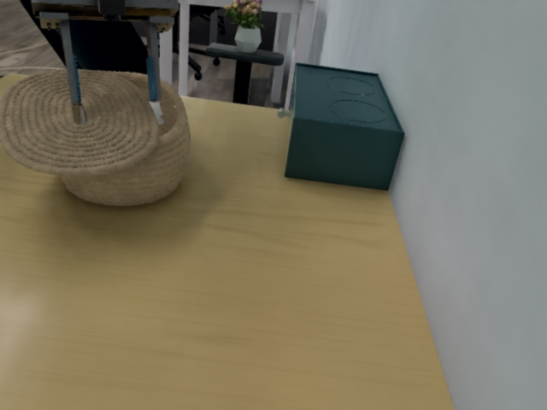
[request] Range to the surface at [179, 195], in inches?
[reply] 22.4 inches
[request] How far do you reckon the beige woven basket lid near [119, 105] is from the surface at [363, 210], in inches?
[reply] 12.2 inches
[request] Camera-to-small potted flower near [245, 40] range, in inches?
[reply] 57.5 inches
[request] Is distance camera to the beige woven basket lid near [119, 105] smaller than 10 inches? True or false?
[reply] false
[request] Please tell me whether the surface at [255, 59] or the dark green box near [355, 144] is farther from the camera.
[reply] the surface at [255, 59]
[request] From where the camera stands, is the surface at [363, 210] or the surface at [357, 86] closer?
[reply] the surface at [363, 210]
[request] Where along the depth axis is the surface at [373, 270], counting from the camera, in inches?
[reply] 19.4 inches
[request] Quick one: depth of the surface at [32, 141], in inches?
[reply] 18.1 inches
